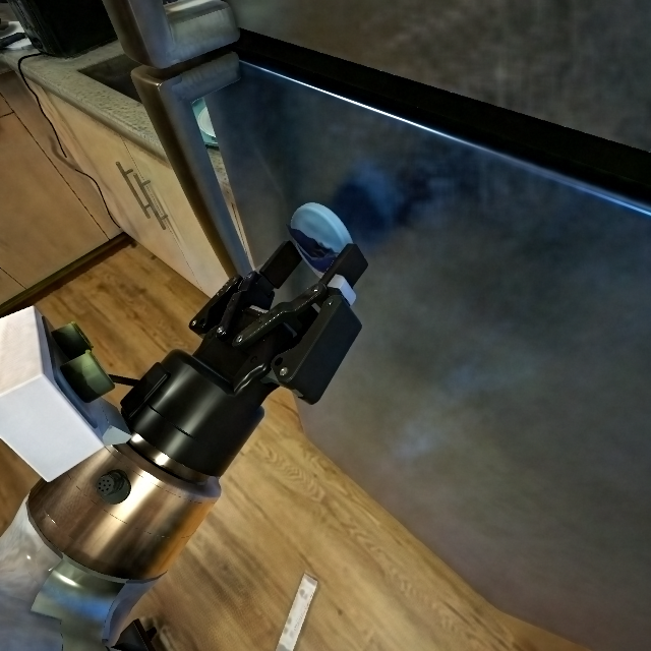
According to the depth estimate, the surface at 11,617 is 13cm from the camera.
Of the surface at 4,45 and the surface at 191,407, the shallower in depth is the surface at 191,407.
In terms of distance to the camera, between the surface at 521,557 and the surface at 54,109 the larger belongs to the surface at 54,109.
